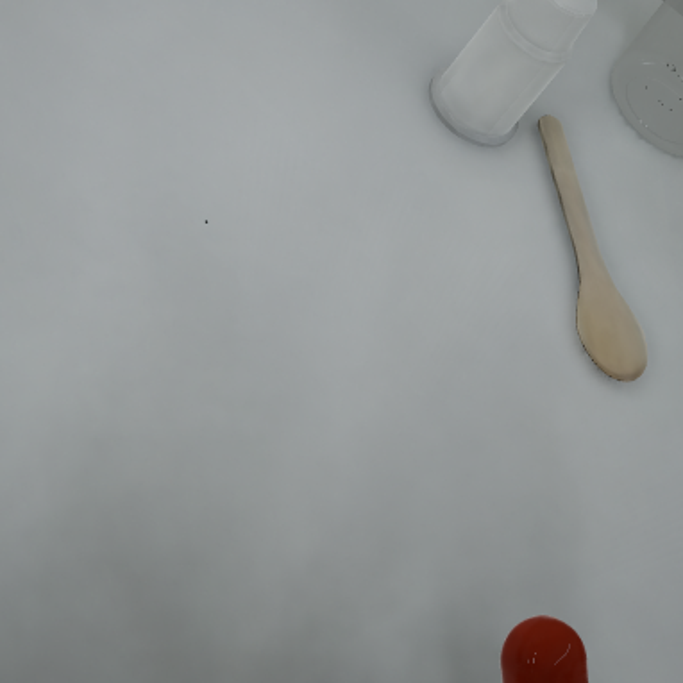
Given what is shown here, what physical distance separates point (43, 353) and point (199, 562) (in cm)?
7.6

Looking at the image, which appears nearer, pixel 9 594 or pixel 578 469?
pixel 9 594

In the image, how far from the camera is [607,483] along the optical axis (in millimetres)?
324

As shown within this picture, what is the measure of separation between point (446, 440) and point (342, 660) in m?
0.082

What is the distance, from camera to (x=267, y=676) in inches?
9.64

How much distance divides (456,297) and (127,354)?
129mm

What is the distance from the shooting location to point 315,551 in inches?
10.48

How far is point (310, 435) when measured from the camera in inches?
11.12

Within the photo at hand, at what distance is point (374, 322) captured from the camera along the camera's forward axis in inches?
12.32

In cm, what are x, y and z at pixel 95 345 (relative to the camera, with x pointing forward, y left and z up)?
(26.5, 7.4, -0.1)

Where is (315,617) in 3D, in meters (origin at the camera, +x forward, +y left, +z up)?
(0.258, 0.008, -0.078)

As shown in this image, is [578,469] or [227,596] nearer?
[227,596]

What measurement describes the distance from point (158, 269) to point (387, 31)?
0.571 feet

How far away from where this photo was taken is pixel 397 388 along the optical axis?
305 millimetres

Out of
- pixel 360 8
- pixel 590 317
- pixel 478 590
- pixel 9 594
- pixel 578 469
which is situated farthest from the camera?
pixel 360 8

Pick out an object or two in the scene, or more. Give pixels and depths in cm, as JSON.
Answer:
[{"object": "wooden spoon", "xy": [594, 326], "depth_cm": 35.5}, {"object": "white shaker", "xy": [462, 92], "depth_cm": 36.5}]

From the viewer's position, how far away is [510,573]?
0.291 meters

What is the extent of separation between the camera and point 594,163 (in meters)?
0.406
